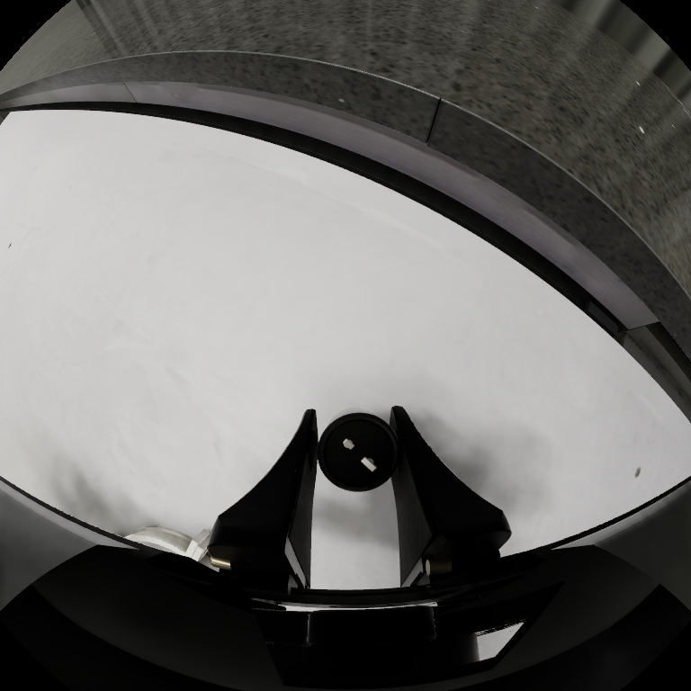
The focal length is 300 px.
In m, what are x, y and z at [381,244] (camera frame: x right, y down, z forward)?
(0.025, -0.068, 0.197)

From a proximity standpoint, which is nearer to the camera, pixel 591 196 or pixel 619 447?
pixel 591 196

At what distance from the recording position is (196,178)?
20.8 cm

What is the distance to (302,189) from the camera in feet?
0.668

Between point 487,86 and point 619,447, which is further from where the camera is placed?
point 619,447

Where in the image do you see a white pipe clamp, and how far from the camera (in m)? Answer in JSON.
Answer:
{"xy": [185, 547], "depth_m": 0.156}

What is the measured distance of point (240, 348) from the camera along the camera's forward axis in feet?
0.614

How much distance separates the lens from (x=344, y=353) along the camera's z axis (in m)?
0.186

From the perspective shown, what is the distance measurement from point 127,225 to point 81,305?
0.081 meters

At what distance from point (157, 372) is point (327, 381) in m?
0.121

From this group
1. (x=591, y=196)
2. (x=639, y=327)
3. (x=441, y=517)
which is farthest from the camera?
(x=639, y=327)

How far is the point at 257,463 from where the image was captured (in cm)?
17.7

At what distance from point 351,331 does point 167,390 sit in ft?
0.434

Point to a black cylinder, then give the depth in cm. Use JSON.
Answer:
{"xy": [370, 455], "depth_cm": 10.0}

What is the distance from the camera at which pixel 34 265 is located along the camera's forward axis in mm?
202

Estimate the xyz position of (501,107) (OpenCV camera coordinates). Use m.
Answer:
(0.083, -0.126, 0.111)

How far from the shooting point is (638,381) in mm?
181

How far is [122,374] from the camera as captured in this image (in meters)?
0.185

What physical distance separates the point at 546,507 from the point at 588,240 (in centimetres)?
18.6
